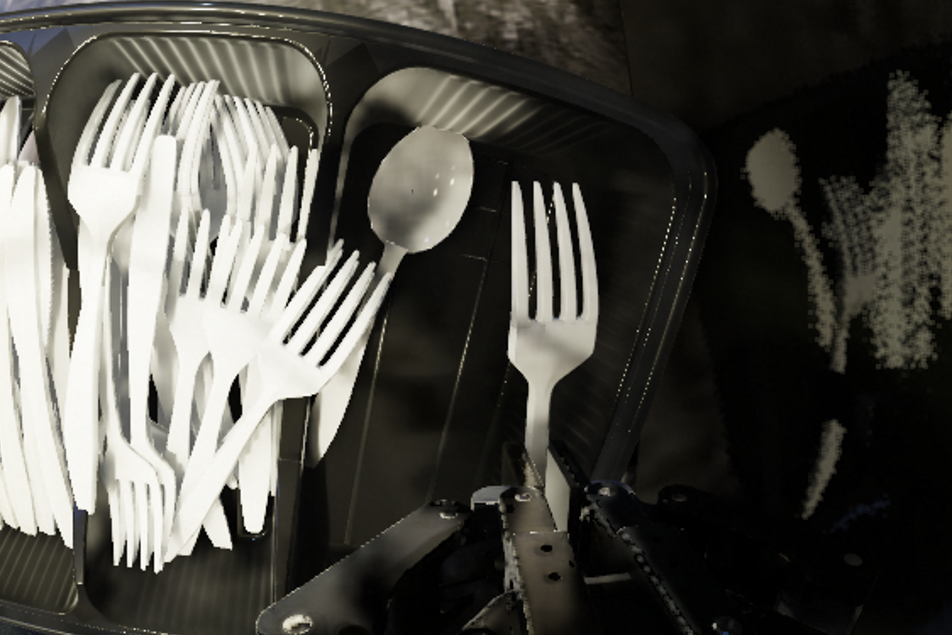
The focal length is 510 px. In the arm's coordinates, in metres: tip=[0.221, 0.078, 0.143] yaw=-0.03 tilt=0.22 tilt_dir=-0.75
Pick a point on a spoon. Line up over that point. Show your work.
Spoon: at (388, 200)
Going straight down, the gripper lands at: (480, 384)
Gap right in the image: about -0.036 m
Gap up in the image: about 0.082 m
Image right, in the arm's axes = (cos(yaw), sin(yaw)) = (cos(-0.03), sin(-0.03)) = (1.000, -0.030)
Image up, in the arm's axes = (-sin(yaw), cos(yaw)) = (0.030, 1.000)
Move = gap right * image right + gap up * image up = -0.036 * (1.000, -0.030) + 0.082 * (0.030, 1.000) = (-0.034, 0.083) m
Goal = tip + move = (0.221, 0.078) + (-0.034, 0.083) = (0.187, 0.161) m
Distance to move = sqrt((-0.034)^2 + 0.083^2) = 0.090 m
Lined up before the move (within 0.02 m)? 0.090 >= 0.02, so no
